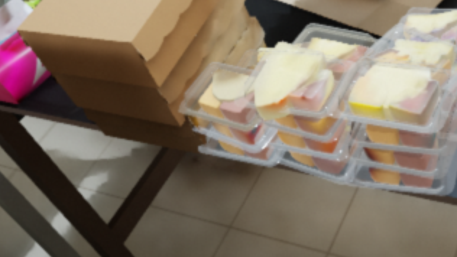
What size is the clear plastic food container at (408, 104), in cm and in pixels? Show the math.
Physical size ≈ 12.2 cm
Edges: (343, 84), (453, 102)
Size in pixels = √((453 − 343)² + (102 − 84)²) = 111 px
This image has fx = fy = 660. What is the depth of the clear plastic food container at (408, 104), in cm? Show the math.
Distance = focal length × physical size / size in pixels = 660 × 12.2 / 111 = 72.5 cm
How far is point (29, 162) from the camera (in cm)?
144.6
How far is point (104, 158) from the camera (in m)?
2.337
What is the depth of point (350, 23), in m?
1.067
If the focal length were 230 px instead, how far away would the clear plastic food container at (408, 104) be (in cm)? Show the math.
Distance = focal length × physical size / size in pixels = 230 × 12.2 / 111 = 25.3 cm
